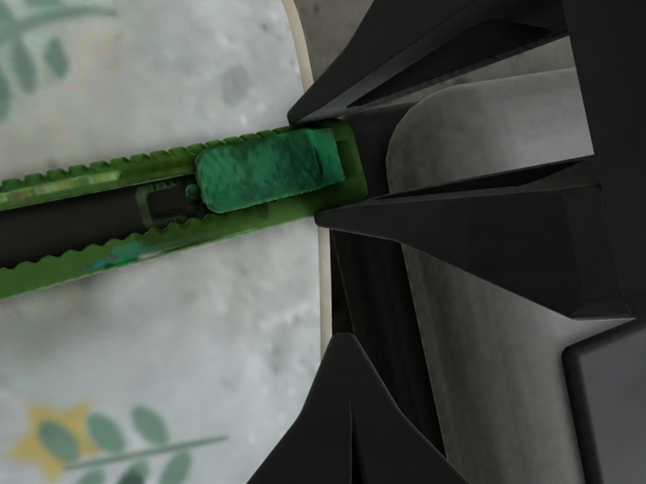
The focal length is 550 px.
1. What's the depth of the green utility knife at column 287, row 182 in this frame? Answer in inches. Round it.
It's roughly 5 in from the lens.
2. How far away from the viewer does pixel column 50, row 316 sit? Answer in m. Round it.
I'd say 0.14 m.
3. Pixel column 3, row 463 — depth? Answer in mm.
That's 135 mm.
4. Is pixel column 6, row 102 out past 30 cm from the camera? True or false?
false
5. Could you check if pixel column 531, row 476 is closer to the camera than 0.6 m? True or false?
true
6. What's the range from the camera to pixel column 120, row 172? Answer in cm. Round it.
Estimated at 12 cm.
